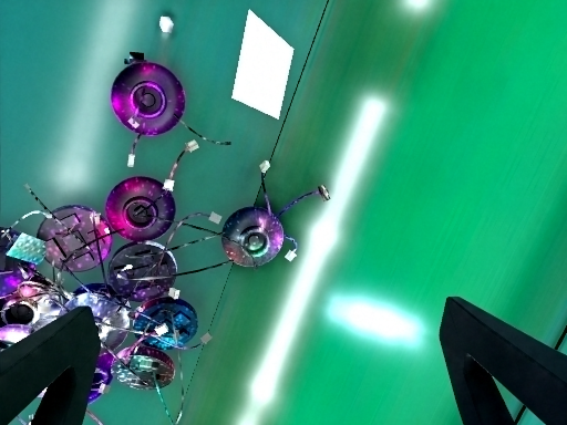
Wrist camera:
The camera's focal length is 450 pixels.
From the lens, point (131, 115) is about 25.8 cm away.
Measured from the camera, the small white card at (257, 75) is 28.0 cm away.
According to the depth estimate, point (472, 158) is 33.3 cm from the camera.
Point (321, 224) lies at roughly 32.0 cm from the camera.
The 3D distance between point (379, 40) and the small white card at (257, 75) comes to 8.4 cm.
